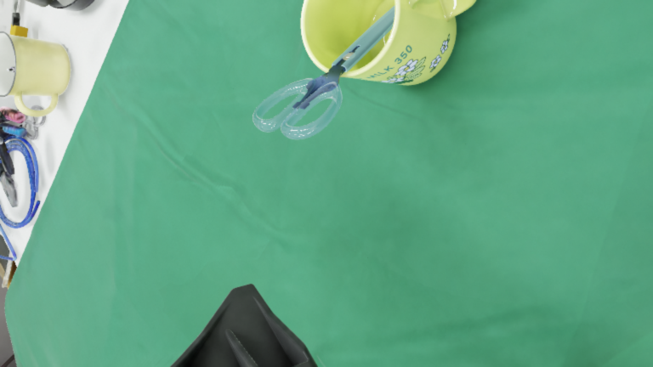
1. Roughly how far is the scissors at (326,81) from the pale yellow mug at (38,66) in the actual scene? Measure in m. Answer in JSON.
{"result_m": 0.619}
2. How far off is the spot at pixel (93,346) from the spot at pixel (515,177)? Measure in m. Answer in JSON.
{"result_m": 0.677}
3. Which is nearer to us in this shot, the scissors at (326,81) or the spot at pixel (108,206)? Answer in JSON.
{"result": "scissors at (326,81)"}
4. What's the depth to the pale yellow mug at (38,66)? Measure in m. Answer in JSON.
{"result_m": 0.822}
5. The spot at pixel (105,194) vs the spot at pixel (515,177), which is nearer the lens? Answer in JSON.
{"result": "spot at pixel (515,177)"}
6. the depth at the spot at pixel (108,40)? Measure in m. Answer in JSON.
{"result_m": 0.798}
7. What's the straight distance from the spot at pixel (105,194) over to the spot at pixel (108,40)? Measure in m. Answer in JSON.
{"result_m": 0.224}
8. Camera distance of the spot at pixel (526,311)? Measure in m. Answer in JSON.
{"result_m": 0.420}
